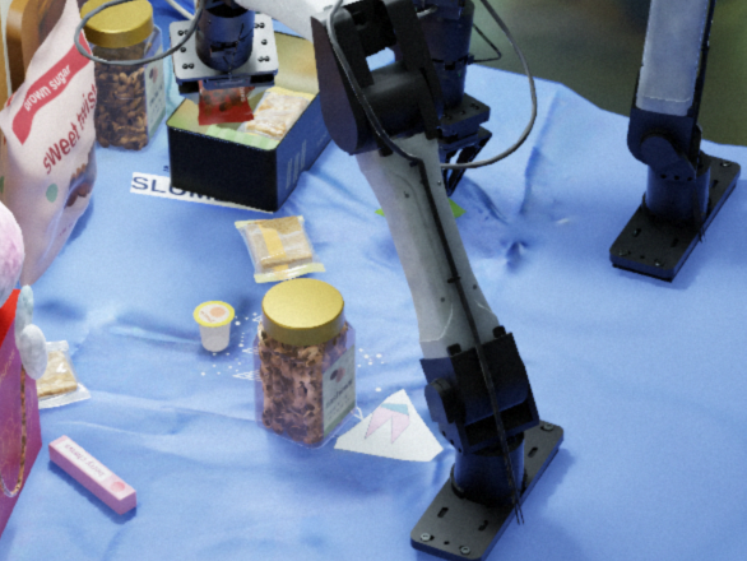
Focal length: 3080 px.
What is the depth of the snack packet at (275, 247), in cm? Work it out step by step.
Real size ≈ 6.4 cm
Edges: (248, 253), (309, 240)
Size in the image = sqrt((309 - 248)^2 + (253 - 240)^2) = 62 px
Distance from the camera = focal length * real size / size in the image = 3080 * 6.4 / 62 = 317.9 cm
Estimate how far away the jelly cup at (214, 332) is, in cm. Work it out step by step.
Real size ≈ 4.9 cm
Edges: (214, 300), (214, 351)
Size in the image = 351 - 300 = 51 px
Distance from the camera = focal length * real size / size in the image = 3080 * 4.9 / 51 = 295.9 cm
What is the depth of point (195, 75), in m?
3.02
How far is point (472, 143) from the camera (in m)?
3.07
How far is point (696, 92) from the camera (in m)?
3.03
